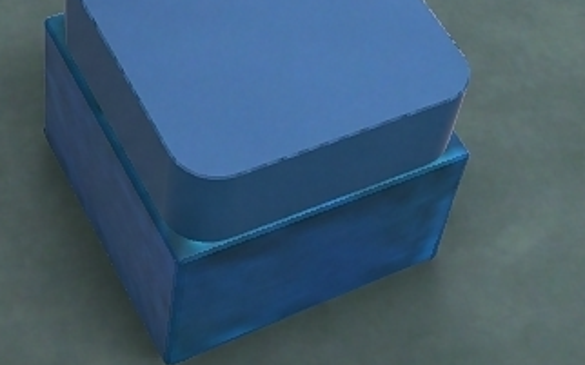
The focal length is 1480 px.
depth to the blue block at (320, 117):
10.2 inches
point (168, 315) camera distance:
11.0 inches
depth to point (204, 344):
11.5 inches
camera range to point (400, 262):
12.1 inches
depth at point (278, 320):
11.8 inches
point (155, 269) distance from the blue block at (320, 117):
1.7 inches
